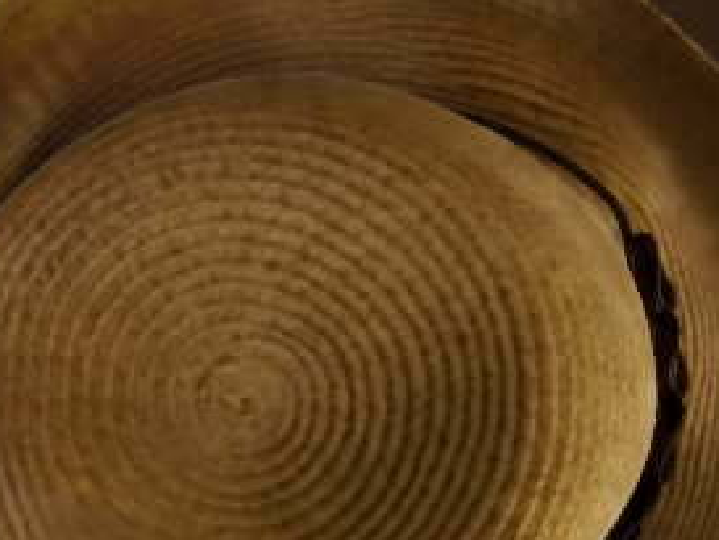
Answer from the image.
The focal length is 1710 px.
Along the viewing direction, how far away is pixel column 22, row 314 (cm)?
38.8
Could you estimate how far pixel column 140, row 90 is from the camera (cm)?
49.0
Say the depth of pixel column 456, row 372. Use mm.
377
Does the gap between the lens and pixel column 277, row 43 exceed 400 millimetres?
yes
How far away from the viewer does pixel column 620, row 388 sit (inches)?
15.0
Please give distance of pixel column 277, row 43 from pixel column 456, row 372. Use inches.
5.9
